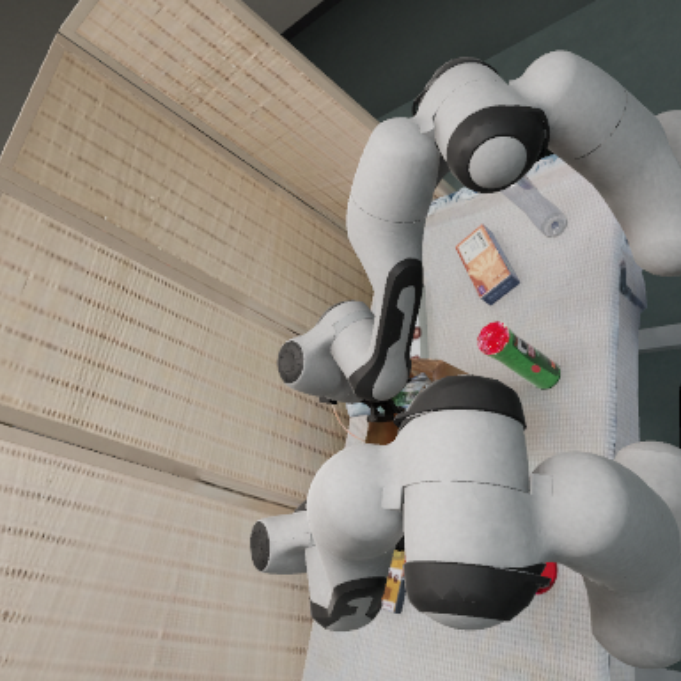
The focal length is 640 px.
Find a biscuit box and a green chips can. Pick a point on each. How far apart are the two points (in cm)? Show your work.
Biscuit box: at (481, 270), depth ≈ 154.3 cm
Green chips can: at (502, 337), depth ≈ 120.6 cm
Offset across the image ≈ 16.8 cm
Depth offset = 154.3 - 120.6 = 33.7 cm
Distance = √(offset across the image² + depth offset²) = √(16.8² + 33.7²) = 37.7 cm
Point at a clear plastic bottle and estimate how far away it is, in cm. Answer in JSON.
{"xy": [555, 222], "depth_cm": 144.4}
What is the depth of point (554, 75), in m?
0.745
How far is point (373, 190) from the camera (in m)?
0.817
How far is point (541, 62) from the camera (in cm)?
76.3
